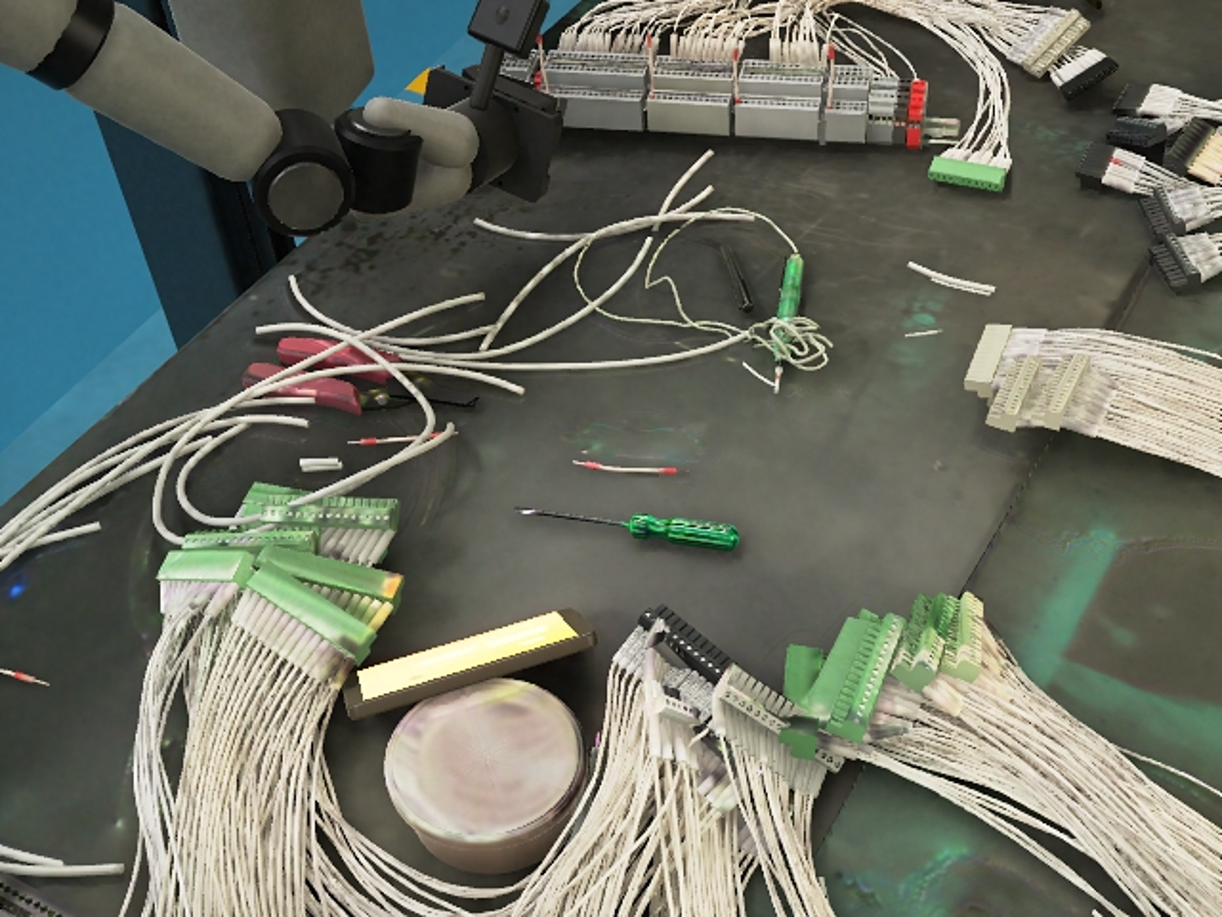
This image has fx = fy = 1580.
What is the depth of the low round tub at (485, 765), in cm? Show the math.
True size ≈ 10.3 cm
Edge pixels: (395, 808), (588, 748)
Size in the image = sqrt((588 - 395)^2 + (808 - 748)^2) = 202 px
Depth = focal length * true size / size in the image = 1580 * 10.3 / 202 = 80.6 cm
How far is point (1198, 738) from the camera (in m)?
0.850
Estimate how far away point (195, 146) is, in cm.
93.3
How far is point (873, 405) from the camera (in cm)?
105.4
